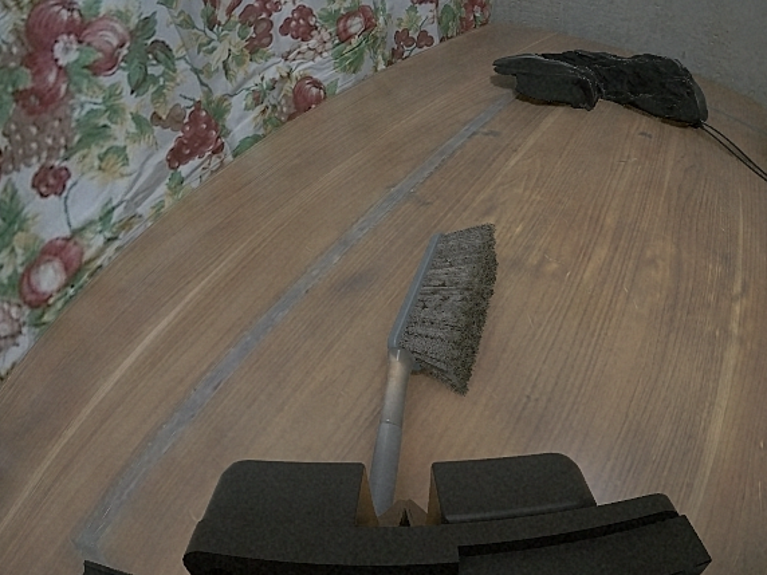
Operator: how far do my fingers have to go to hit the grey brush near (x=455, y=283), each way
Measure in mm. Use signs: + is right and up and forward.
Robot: +39, +37, +164
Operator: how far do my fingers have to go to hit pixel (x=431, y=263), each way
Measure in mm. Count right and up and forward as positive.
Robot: +23, +47, +181
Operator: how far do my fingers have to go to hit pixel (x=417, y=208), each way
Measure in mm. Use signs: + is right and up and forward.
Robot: +19, +71, +296
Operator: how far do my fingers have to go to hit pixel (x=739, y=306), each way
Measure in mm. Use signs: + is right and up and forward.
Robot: +317, +24, +155
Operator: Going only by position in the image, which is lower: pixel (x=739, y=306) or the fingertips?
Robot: the fingertips
